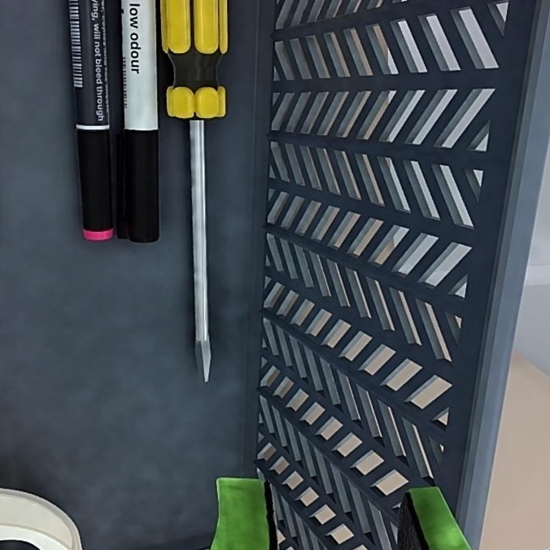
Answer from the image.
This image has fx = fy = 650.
### How far away from the viewer does the spot at (147, 6) sit in centimeters? Tell me briefly.
Roughly 20.0 cm.

### From where this photo was taken, how far away is the marker pen at pixel (97, 229) in centimeters? Tell me briefly.
The marker pen at pixel (97, 229) sits about 21.5 cm away.

### I'd like the distance from the camera to the spot at (523, 82). Give it in centimeters. Tell me briefly.
12.8 cm.

### Can you tell how far the spot at (132, 313) is from the camera in centimeters? Tell me briefly.
Maybe 23.8 cm.

### please estimate depth for the spot at (106, 107)
Give it in centimeters. Tell me briefly.
20.6 cm or so.

### I'd like the distance from the camera to the spot at (501, 45). Give it in centimeters. Tell me briefly.
I'd estimate 13.2 cm.

